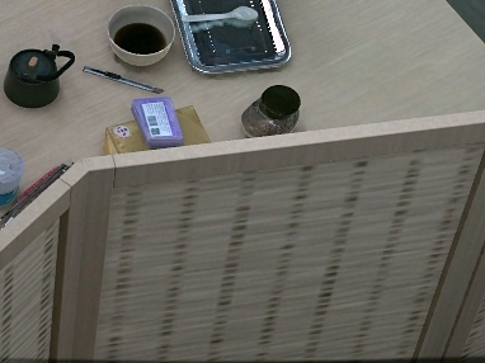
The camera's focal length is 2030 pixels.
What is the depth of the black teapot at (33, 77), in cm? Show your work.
True span ≈ 10.9 cm
Endpoints: (19, 106), (48, 49)
Apparent span = √((48 - 19)² + (106 - 49)²) = 64 px
Depth = focal length × true span / apparent span = 2030 × 10.9 / 64 = 345.7 cm
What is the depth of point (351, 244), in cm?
243.0
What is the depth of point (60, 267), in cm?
226.7
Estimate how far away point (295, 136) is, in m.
2.228
